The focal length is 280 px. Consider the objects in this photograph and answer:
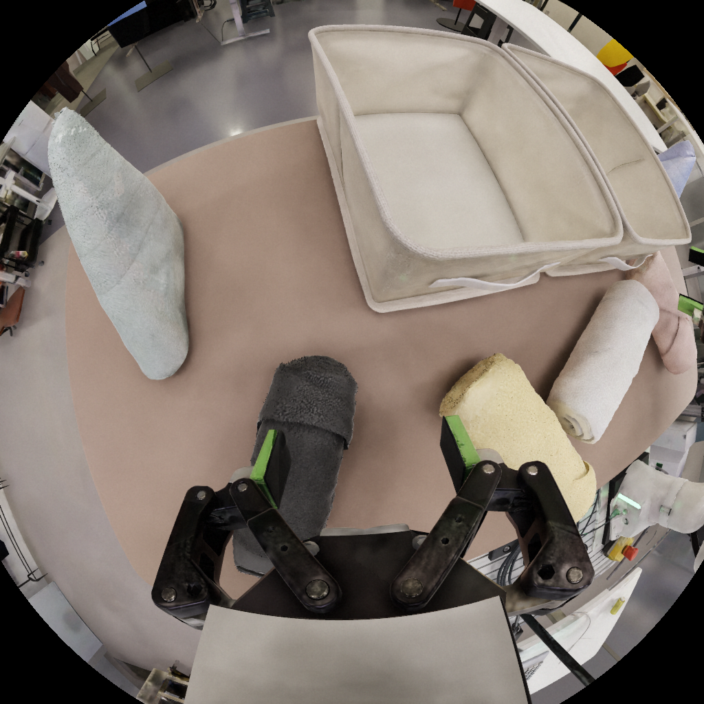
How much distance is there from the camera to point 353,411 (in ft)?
0.707

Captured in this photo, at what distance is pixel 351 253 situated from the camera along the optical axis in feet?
0.884

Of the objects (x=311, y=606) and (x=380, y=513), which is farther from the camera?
(x=380, y=513)

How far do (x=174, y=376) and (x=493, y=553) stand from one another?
601 mm

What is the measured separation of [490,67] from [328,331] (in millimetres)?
384

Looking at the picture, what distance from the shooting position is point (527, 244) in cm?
13.4

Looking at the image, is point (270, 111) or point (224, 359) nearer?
point (224, 359)

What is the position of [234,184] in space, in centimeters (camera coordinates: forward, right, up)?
(27.5, -14.0, 20.0)

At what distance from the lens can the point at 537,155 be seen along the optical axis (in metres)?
0.200

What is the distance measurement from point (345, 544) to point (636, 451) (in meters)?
0.538

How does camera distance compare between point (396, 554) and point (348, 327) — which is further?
point (348, 327)

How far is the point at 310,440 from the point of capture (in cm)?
19.1

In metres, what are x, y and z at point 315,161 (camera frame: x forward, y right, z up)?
(0.279, -0.043, 0.225)

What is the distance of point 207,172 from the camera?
27.4 cm

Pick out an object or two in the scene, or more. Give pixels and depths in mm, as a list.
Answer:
- white rolled towel [583, 379]: 213 mm
- light blue gray towel [112, 229]: 149 mm
- beige fabric bin [454, 157]: 277 mm

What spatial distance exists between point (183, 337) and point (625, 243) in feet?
1.433

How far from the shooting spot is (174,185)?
0.273 meters

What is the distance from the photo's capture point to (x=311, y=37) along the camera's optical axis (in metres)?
0.135
